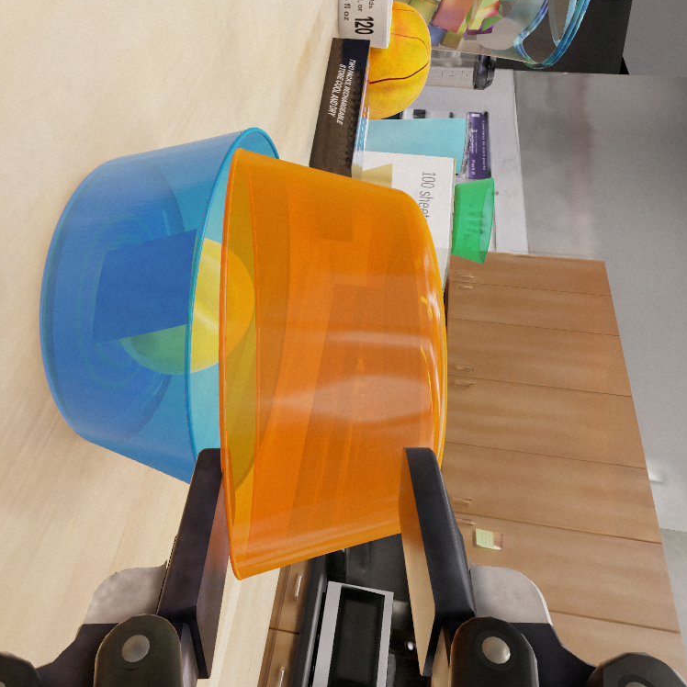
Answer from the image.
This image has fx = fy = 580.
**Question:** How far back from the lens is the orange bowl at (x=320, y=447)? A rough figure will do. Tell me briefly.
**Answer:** I'd say 12 cm.

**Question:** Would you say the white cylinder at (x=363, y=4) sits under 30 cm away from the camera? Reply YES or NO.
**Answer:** NO

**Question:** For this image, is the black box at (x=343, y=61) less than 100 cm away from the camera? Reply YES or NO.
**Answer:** YES

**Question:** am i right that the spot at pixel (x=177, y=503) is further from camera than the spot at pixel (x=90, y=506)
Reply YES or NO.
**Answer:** YES

